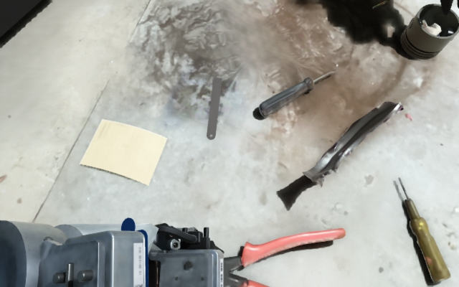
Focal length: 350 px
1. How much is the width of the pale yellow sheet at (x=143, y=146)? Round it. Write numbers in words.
four inches
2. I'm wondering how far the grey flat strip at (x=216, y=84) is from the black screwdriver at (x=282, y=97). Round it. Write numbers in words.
four inches
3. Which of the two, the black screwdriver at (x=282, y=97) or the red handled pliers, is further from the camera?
the black screwdriver
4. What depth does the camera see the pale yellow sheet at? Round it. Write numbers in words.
eighteen inches
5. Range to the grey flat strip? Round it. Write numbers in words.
twenty inches
